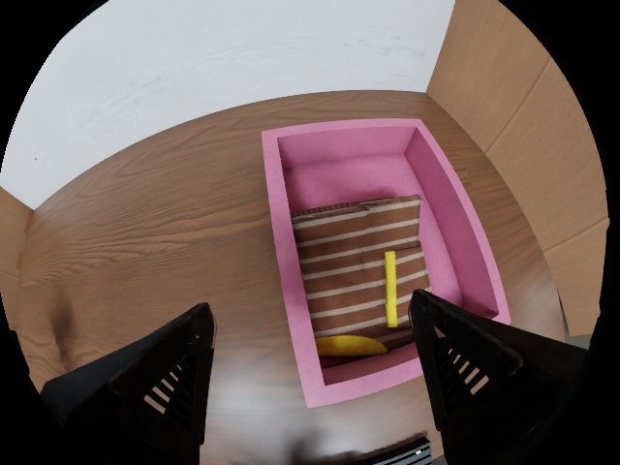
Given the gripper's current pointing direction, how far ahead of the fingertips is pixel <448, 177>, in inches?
8.3 inches.
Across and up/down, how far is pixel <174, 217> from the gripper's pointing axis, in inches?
Left by 9.3 inches, then down by 2.1 inches.
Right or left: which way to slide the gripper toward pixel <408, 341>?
Right.
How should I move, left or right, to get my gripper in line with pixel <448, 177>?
Right.
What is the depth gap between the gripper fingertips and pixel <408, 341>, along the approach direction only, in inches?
3.6 inches.
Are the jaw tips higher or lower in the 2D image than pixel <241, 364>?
Higher.
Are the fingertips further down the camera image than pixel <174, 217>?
Yes.
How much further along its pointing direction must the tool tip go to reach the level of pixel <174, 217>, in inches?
10.2 inches.
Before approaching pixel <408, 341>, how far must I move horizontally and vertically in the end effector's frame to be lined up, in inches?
Right by 5.3 inches, then down by 6.7 inches.
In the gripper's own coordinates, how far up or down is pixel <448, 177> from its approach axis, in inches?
Up by 1.0 inches.
